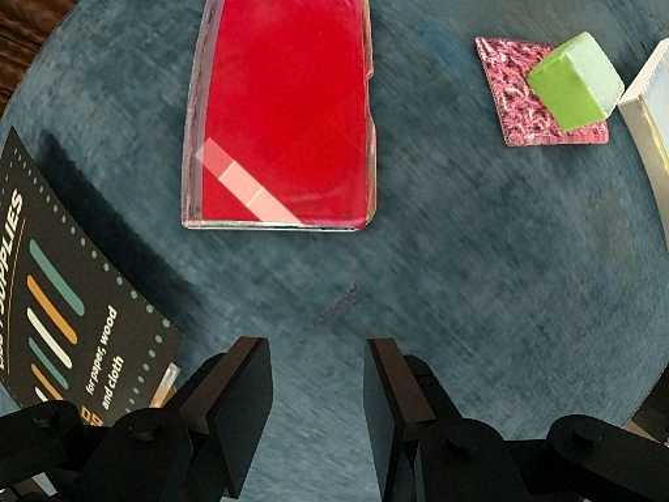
### Estimate the camera's range to the spot at pixel (353, 458).
5.6 in

### Tell me the distance from the viewpoint to the pink speckled slab @ (495, 55).
4.4 in

### Depth estimate for the spot at pixel (173, 169), please.
4.9 in

### What's the z-distance of the spot at pixel (653, 199) from the camera?
4.9 in

### The spot at pixel (307, 232) is how far from the camera?
5.0 in

### Depth to the spot at pixel (139, 204), please.
4.9 in

### Estimate the true distance between the spot at pixel (653, 199) and the spot at pixel (353, 458).
11.0 in

### Give me the depth of the spot at pixel (528, 237).
5.0 in

